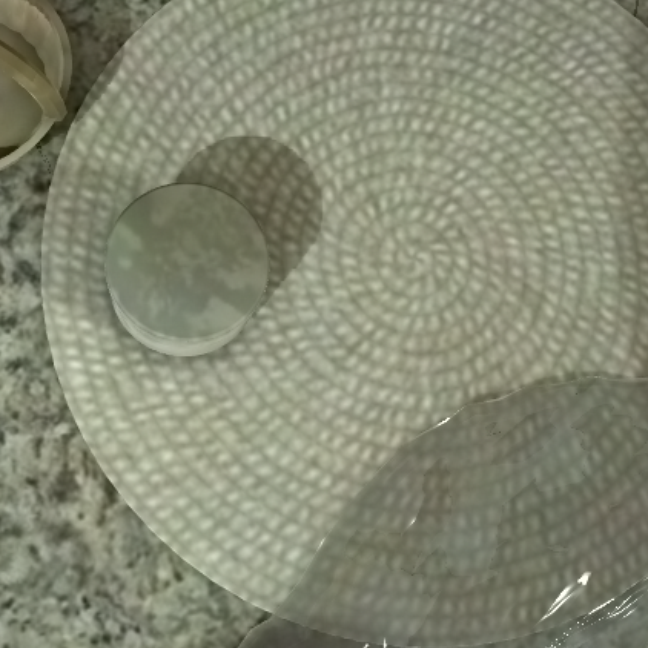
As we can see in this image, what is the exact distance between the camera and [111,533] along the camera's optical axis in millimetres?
390

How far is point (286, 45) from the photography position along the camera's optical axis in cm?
45.4

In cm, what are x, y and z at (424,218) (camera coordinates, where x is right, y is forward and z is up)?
(4.8, 44.9, 5.3)

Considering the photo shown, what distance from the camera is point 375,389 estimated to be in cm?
42.6

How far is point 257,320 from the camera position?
42.2 centimetres

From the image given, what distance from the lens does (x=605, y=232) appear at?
0.467 meters

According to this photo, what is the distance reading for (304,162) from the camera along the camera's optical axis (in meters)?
0.443

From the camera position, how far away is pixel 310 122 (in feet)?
1.470

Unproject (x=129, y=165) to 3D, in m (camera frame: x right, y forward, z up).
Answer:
(-0.099, 0.425, 0.080)

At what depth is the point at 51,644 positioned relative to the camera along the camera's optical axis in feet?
1.229

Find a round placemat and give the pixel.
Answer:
(447,126)
